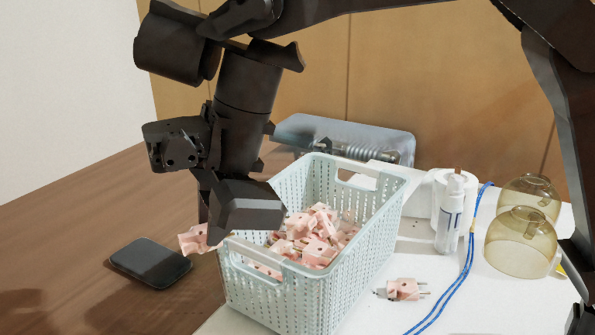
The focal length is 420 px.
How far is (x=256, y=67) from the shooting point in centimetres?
36.1

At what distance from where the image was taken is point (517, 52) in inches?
46.18

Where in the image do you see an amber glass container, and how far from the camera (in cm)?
[528,252], 59.8 cm

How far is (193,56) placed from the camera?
0.36 metres

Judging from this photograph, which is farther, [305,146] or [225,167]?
[305,146]

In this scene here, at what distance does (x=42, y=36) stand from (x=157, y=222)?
44.18 inches

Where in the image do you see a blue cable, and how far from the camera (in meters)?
[471, 233], 0.692 meters

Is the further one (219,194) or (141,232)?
(141,232)

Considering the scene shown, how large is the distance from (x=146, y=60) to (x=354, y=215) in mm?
431

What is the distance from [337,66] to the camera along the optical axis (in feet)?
4.80

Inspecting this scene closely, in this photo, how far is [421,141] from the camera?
1422 millimetres

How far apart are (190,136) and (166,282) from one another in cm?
35.1

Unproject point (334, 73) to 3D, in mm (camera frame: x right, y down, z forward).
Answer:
(131, -334, 1480)

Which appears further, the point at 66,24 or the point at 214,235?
the point at 66,24

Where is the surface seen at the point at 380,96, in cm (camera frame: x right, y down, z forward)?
(28.5, -24.3, 142.8)

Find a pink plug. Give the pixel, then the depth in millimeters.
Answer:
[195,236], 449 millimeters

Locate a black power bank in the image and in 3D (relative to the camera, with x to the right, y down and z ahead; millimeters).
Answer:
(165, 266), at (-210, 157, 663)

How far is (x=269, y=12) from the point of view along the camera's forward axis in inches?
12.81

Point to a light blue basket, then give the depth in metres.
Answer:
[350,275], 0.519 metres

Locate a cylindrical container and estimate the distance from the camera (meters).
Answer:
(454, 198), 0.625 meters

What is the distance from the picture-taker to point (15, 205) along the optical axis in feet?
2.83

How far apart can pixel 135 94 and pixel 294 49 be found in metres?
1.73

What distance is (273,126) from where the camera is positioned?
40.0 centimetres
